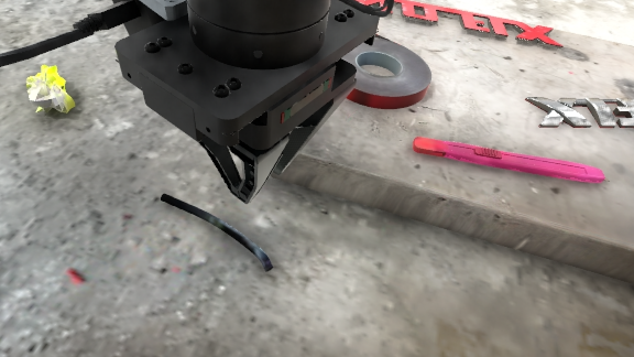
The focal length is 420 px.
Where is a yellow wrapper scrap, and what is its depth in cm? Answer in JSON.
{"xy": [42, 95], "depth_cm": 35.6}
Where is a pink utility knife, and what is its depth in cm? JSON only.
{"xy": [460, 150], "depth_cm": 31.1}
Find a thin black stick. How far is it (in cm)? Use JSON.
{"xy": [185, 207], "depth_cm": 30.6}
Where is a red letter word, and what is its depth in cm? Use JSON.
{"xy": [525, 33], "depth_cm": 43.2}
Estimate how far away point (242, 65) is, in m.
0.158
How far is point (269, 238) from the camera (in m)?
0.300
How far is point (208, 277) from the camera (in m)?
0.277
